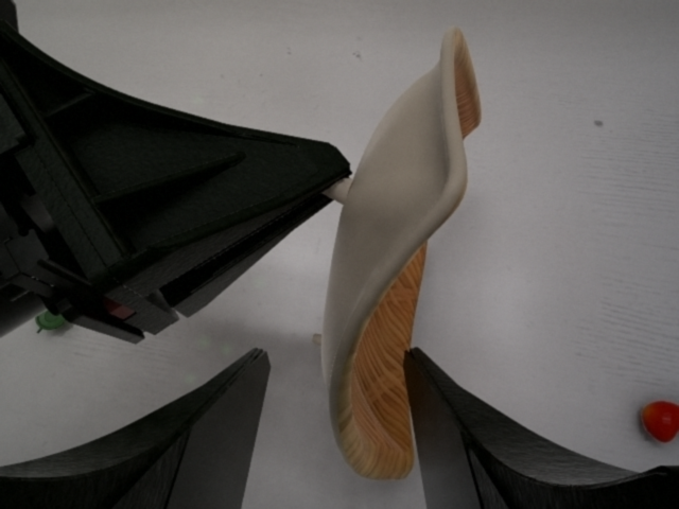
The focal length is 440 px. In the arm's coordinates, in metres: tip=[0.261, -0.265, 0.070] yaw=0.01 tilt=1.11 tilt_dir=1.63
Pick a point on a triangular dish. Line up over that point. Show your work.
Triangular dish: at (366, 411)
Where the gripper would land: (336, 345)
Gap right in the picture ≈ 0.005 m
Gap up in the picture ≈ -0.024 m
Picture right, in the arm's axes = (cos(yaw), sin(yaw)) = (cos(0.01), sin(0.01)) = (1.000, 0.010)
Picture up, in the arm's axes = (-sin(yaw), cos(yaw)) = (-0.010, 1.000)
Move = gap right × picture right + gap up × picture up = 0.005 × (1.000, 0.010) + (-0.024) × (-0.010, 1.000) = (0.005, -0.024) m
Goal = tip + move = (0.261, -0.265) + (0.005, -0.024) = (0.266, -0.289) m
Length of the move = √(0.005² + (-0.024)²) = 0.025 m
Lined up to begin with (within 0.02 m)? 0.025 ≥ 0.02, so no
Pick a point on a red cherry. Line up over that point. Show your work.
Red cherry: at (654, 415)
Where the gripper would land: (336, 345)
Gap right in the picture ≈ 0.174 m
Gap up in the picture ≈ -0.027 m
Picture right, in the arm's axes = (cos(yaw), sin(yaw)) = (cos(0.01), sin(0.01)) = (1.000, 0.010)
Picture up, in the arm's axes = (-sin(yaw), cos(yaw)) = (-0.010, 1.000)
Move = gap right × picture right + gap up × picture up = 0.174 × (1.000, 0.010) + (-0.027) × (-0.010, 1.000) = (0.174, -0.025) m
Goal = tip + move = (0.261, -0.265) + (0.174, -0.025) = (0.435, -0.290) m
Length of the move = √(0.174² + (-0.025)²) = 0.176 m
Lined up to begin with (within 0.02 m)? 0.176 ≥ 0.02, so no
